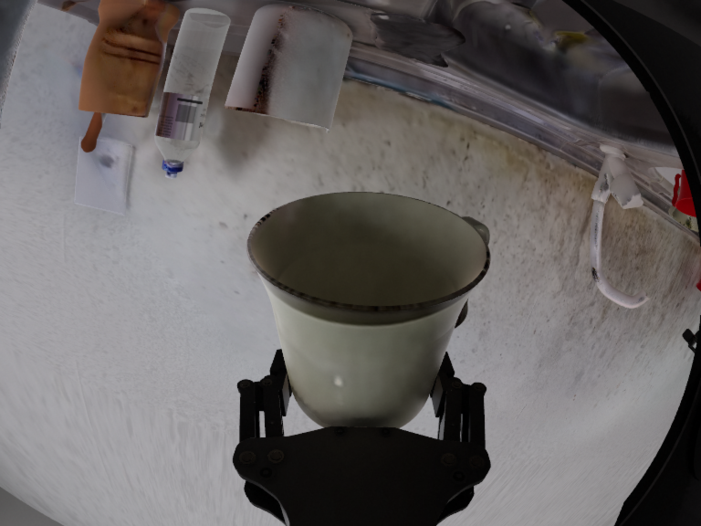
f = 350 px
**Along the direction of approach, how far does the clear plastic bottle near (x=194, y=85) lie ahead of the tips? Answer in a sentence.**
The clear plastic bottle near (x=194, y=85) lies ahead of the gripper tips, along the gripper axis, by 28.1 centimeters.

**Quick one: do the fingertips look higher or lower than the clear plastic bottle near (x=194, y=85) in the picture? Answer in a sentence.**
In the picture, the fingertips appear lower than the clear plastic bottle near (x=194, y=85).

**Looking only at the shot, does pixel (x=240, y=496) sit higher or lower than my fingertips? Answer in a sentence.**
In the shot, pixel (x=240, y=496) appears lower than the fingertips.

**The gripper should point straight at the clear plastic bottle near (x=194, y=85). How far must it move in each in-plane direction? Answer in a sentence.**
Pointing the fingers straight at the clear plastic bottle near (x=194, y=85) calls for a shift of 20.2 centimeters to the left and 16.2 centimeters up.

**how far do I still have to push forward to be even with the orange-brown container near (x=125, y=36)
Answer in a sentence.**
In the gripper's forward direction, the gap from the tips to the orange-brown container near (x=125, y=36) measures 23.2 centimeters.

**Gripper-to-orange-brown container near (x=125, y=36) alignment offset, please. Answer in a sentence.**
The end effector points straight at the orange-brown container near (x=125, y=36) after shifting 27.2 centimeters to the left and 23.4 centimeters up.

